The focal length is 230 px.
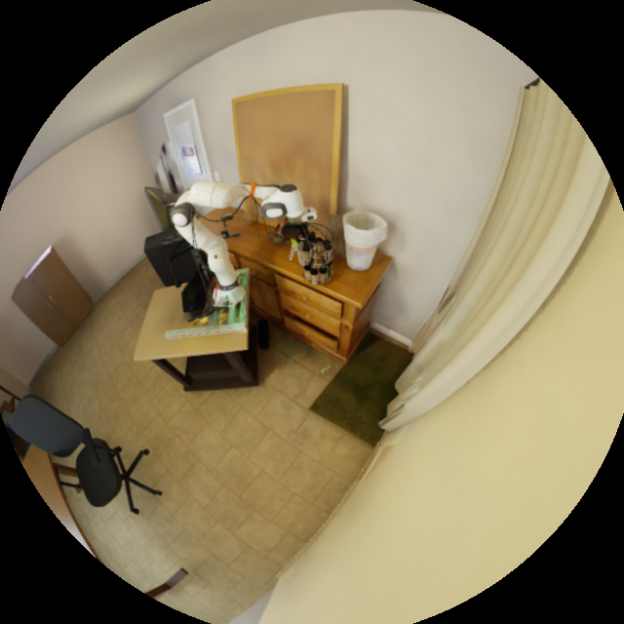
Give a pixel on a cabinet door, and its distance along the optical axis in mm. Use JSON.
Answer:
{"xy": [266, 295], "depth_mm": 1904}

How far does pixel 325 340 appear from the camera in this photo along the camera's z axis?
1773 mm

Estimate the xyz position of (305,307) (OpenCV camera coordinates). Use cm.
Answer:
(-4.6, -3.2, 162.4)

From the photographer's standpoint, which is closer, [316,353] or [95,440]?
[95,440]

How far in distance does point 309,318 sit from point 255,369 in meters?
0.627

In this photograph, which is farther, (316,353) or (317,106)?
(316,353)

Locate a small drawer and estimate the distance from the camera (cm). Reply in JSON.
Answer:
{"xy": [262, 275], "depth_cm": 166.6}

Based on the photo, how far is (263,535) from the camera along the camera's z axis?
3.413 feet

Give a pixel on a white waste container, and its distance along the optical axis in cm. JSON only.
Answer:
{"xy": [371, 226], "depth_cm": 127.1}

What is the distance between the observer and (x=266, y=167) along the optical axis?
1.371 meters

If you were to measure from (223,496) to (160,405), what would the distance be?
1028mm

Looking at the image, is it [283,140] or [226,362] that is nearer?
[283,140]

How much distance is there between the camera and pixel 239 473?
1.358m

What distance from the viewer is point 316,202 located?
1.369m

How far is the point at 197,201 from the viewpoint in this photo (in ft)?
2.513

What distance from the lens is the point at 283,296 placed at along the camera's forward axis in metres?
1.712

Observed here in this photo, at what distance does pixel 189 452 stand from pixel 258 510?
734 mm

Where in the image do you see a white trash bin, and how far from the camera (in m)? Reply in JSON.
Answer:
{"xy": [361, 263], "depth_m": 1.310}

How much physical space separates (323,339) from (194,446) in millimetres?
1425

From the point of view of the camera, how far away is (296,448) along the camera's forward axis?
149.5 centimetres

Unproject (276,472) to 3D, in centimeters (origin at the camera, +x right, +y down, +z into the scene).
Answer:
(-26.5, 119.5, 137.4)
